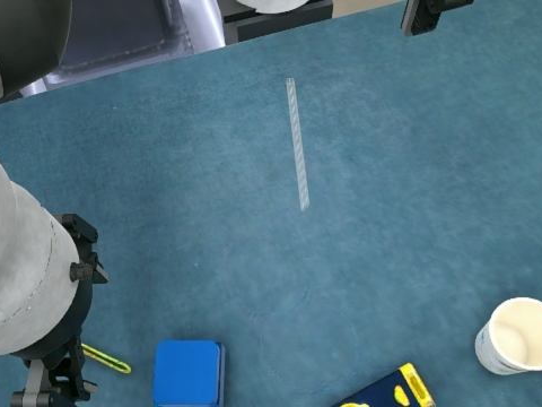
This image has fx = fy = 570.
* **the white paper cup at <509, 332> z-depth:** 59.3cm
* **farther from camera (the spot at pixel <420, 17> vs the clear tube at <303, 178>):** the clear tube at <303, 178>
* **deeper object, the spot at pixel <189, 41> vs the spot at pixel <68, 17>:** the spot at pixel <189, 41>
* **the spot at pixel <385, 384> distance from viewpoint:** 55.7cm
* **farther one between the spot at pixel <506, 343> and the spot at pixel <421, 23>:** the spot at pixel <506, 343>
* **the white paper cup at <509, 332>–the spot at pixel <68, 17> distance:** 51.9cm
